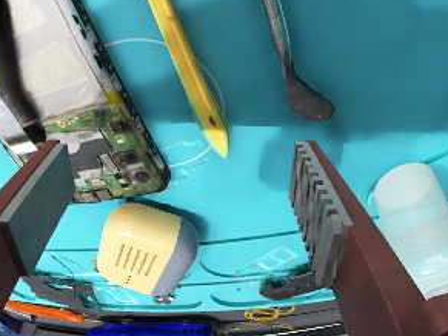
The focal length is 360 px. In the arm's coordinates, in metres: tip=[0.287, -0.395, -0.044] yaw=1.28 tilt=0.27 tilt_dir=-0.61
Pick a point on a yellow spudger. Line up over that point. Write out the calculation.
Yellow spudger: at (213, 114)
Spot straight below the gripper: (192, 107)
Offset right in the picture ≈ 0.009 m
Offset up in the picture ≈ -0.001 m
Picture right, in the arm's axes = (cos(yaw), sin(yaw)) = (cos(1.28), sin(1.28)) = (0.287, 0.958)
Picture up, in the arm's axes = (-sin(yaw), cos(yaw)) = (-0.958, 0.287)
Move = offset right · picture right + offset up · picture up = 0.009 · (0.287, 0.958) + (-0.001) · (-0.958, 0.287) = (0.004, 0.008) m
Goal = tip + move = (0.287, -0.395) + (0.004, 0.008) = (0.291, -0.387) m
Length of the move = √(0.004² + 0.008²) = 0.009 m
Lined up before moving (within 0.02 m)? 0.009 < 0.02, so yes
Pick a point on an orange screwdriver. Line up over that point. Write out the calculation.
Orange screwdriver: at (42, 310)
Spot straight below the gripper: (192, 107)
Offset right in the picture ≈ -0.155 m
Offset up in the picture ≈ -0.249 m
Picture right, in the arm's axes = (cos(yaw), sin(yaw)) = (cos(1.28), sin(1.28)) = (0.287, 0.958)
Picture up, in the arm's axes = (-sin(yaw), cos(yaw)) = (-0.958, 0.287)
Move = offset right · picture right + offset up · picture up = -0.155 · (0.287, 0.958) + (-0.249) · (-0.958, 0.287) = (0.194, -0.220) m
Goal = tip + move = (0.287, -0.395) + (0.194, -0.220) = (0.481, -0.615) m
Length of the move = √(0.194² + (-0.220)²) = 0.293 m
Lined up before moving (within 0.02 m)? 0.293 ≥ 0.02, so no
